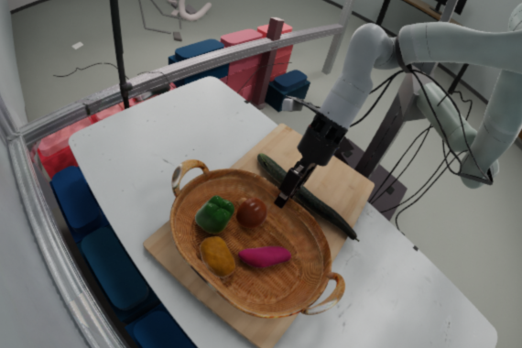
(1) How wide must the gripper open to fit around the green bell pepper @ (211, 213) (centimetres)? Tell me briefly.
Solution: Something like 6.4 centimetres.
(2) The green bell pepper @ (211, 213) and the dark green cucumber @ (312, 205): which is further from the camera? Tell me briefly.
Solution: the dark green cucumber
